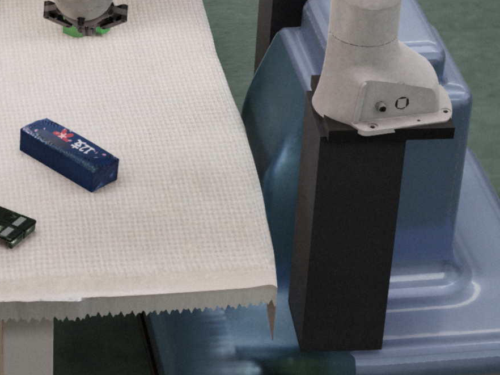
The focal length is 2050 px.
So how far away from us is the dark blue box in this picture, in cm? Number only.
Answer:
312
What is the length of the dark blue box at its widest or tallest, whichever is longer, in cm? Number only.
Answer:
17
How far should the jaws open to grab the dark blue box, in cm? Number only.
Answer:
7
